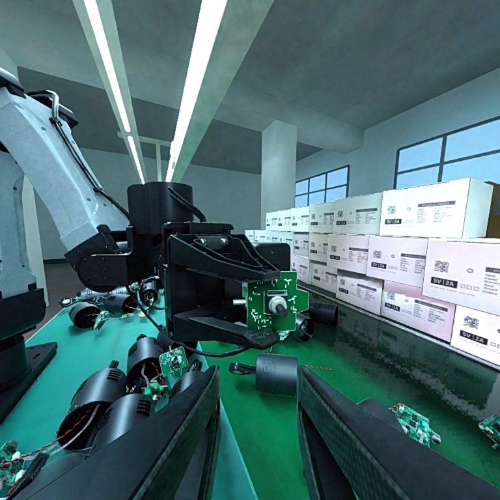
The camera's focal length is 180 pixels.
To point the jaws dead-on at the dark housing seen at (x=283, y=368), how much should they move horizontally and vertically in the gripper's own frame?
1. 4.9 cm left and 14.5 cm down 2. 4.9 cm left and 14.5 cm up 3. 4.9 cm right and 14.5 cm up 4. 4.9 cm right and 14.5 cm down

4

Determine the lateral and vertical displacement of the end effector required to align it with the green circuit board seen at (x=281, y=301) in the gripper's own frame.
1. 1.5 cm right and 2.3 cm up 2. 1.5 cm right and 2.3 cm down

1

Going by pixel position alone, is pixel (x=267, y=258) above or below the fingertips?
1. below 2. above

2

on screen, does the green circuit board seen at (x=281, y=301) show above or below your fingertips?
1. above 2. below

1

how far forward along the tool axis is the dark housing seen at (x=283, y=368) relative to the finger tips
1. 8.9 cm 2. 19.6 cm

2

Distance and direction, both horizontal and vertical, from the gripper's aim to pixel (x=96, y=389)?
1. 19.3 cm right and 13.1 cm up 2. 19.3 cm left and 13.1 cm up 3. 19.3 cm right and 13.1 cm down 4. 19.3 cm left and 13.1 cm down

4

